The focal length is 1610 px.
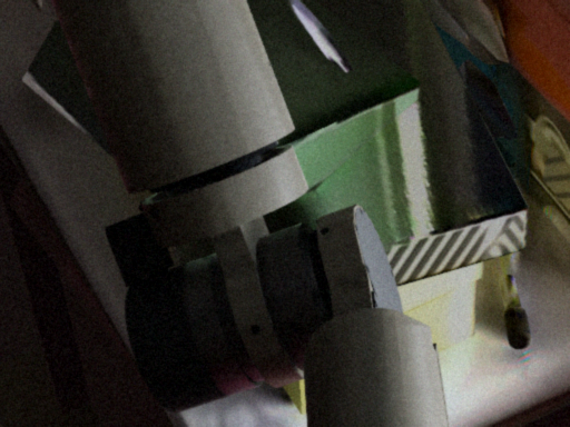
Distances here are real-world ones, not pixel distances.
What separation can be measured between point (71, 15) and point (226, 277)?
16.0 centimetres

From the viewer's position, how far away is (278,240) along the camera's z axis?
86.3 cm

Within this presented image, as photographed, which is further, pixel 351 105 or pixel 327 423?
pixel 351 105

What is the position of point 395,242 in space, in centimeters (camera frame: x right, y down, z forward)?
(7.1, 1.9, 102.8)

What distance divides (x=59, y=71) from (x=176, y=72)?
1.053 ft

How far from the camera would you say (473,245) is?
1052 mm

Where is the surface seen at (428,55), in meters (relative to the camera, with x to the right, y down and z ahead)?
(0.102, -0.113, 1.147)

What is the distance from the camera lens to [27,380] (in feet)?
6.899

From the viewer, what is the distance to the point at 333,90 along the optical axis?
1.075 m

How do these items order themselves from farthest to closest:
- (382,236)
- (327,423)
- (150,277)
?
1. (382,236)
2. (150,277)
3. (327,423)

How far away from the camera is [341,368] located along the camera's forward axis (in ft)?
2.547

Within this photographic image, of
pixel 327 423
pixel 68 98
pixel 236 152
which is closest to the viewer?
pixel 327 423

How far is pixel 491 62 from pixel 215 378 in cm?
38.0

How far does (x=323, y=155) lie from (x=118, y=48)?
10.19 inches

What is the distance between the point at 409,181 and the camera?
1064mm

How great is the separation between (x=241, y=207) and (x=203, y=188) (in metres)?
0.022

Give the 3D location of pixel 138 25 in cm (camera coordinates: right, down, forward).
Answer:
(-7.4, -9.6, 81.7)

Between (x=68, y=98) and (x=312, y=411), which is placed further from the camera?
(x=68, y=98)

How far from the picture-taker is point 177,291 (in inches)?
34.09

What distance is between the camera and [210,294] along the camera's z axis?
2.812 feet

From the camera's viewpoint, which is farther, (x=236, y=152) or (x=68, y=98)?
(x=68, y=98)

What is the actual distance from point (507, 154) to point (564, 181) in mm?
60

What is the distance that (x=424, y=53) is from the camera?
3.767 feet
